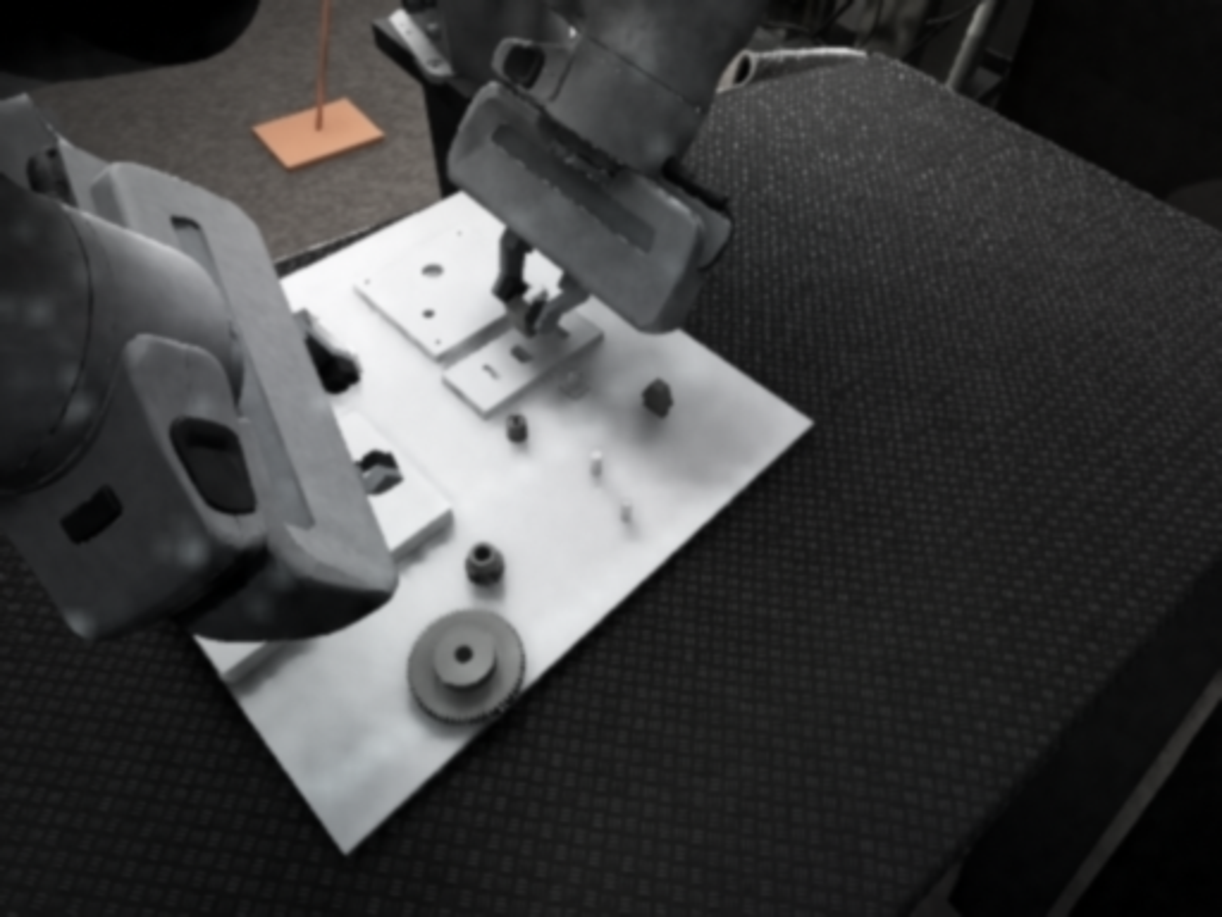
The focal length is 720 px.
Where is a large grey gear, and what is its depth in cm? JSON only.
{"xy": [454, 703], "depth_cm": 37.2}
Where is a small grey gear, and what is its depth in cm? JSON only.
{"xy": [480, 559], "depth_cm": 42.6}
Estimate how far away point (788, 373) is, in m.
0.55
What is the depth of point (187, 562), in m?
0.20
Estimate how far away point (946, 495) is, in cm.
48.5
